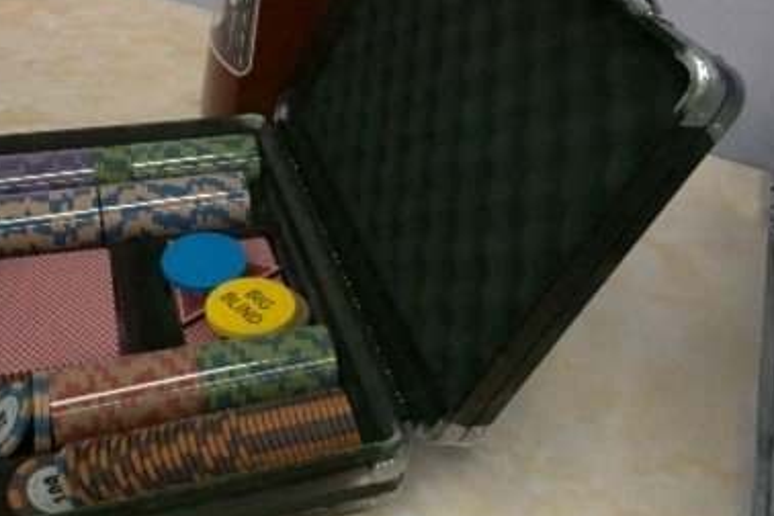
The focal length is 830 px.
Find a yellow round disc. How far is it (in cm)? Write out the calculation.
Pixel: (273, 314)
Edges: (204, 308), (294, 308)
Apparent span = 294 - 204 = 90 px
True span: about 4.9 cm
Depth = focal length * true span / apparent span = 830 * 4.9 / 90 = 45.2 cm
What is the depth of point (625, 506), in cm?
41.5
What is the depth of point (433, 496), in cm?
40.8
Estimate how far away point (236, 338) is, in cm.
42.4
